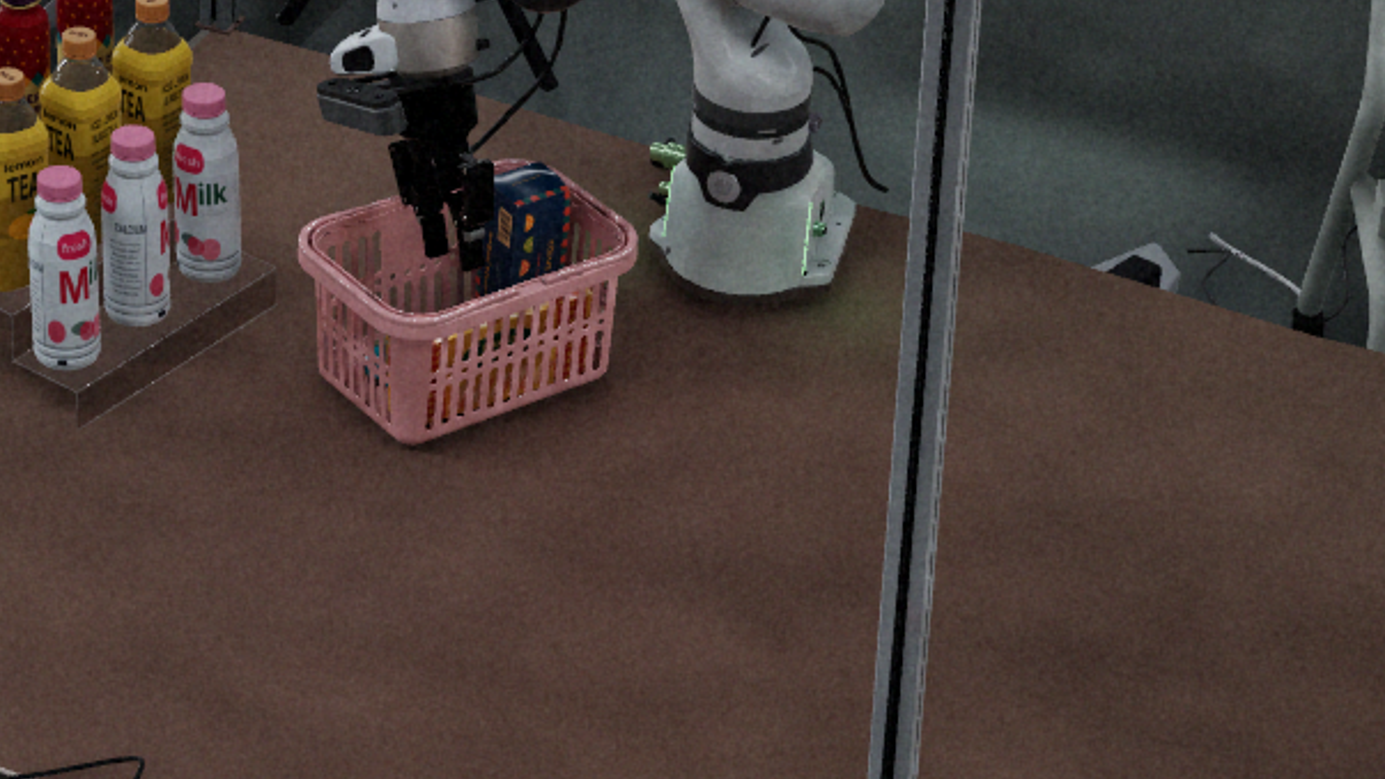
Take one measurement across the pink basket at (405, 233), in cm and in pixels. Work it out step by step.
True size ≈ 28.1 cm
Edges: (317, 336), (617, 278)
Apparent size = sqrt((617 - 317)^2 + (336 - 278)^2) = 306 px
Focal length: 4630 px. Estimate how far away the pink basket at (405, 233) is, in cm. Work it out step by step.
Distance = focal length * true size / apparent size = 4630 * 28.1 / 306 = 425.2 cm
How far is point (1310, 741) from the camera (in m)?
3.883
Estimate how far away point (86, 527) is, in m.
4.077
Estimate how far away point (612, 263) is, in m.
4.208
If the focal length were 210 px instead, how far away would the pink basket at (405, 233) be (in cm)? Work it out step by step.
Distance = focal length * true size / apparent size = 210 * 28.1 / 306 = 19.3 cm
